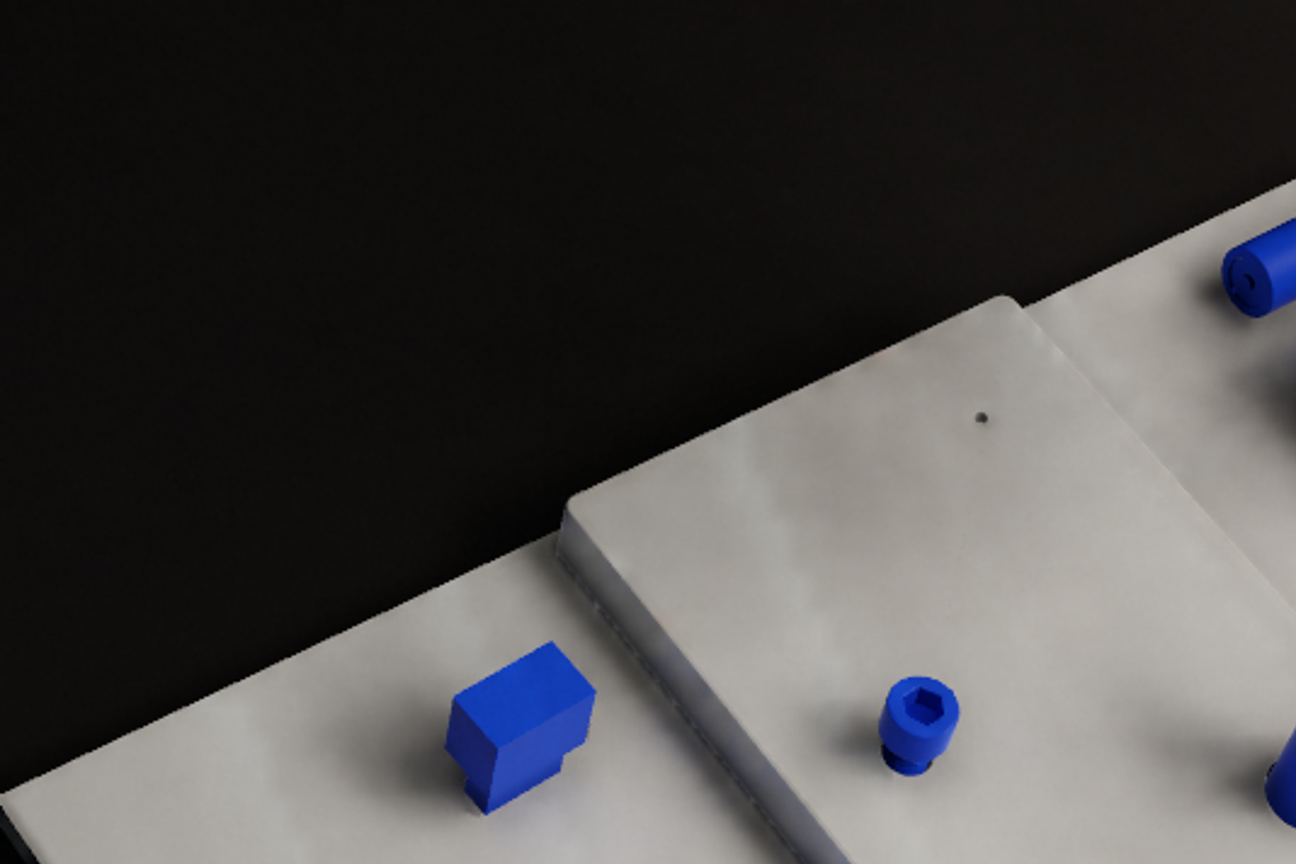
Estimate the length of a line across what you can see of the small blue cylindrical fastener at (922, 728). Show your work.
Real size ~ 1.3 cm
Edge pixels: (881, 712), (951, 740)
Size in the image = sqrt((951 - 881)**2 + (740 - 712)**2) = 75 px
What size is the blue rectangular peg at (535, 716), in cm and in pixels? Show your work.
Real size ~ 2.7 cm
Edge pixels: (456, 763), (590, 684)
Size in the image = sqrt((590 - 456)**2 + (763 - 684)**2) = 156 px
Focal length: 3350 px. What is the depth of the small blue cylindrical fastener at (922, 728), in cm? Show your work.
Distance from the camera = focal length * real size / size in the image = 3350 * 1.3 / 75 = 58.1 cm
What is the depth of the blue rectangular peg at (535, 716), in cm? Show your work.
Distance from the camera = focal length * real size / size in the image = 3350 * 2.7 / 156 = 58.0 cm
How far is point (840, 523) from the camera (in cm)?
60.8
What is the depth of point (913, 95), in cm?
70.0
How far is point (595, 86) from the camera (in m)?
0.686
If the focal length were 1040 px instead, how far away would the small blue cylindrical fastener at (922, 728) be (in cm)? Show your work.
Distance from the camera = focal length * real size / size in the image = 1040 * 1.3 / 75 = 18.0 cm
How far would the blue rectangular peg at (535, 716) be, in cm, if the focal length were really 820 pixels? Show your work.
Distance from the camera = focal length * real size / size in the image = 820 * 2.7 / 156 = 14.2 cm
